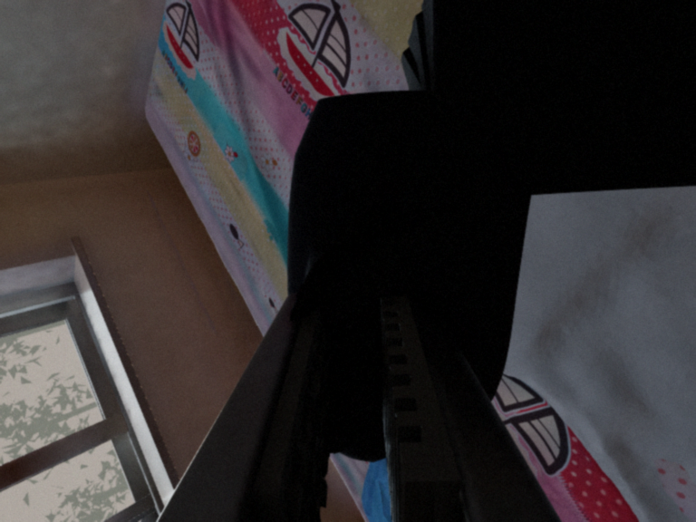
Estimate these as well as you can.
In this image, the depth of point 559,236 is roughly 50 centimetres.
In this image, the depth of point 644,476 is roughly 50 centimetres.
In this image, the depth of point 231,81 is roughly 93 centimetres.
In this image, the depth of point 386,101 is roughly 6 centimetres.
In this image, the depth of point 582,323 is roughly 51 centimetres.
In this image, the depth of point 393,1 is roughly 60 centimetres.
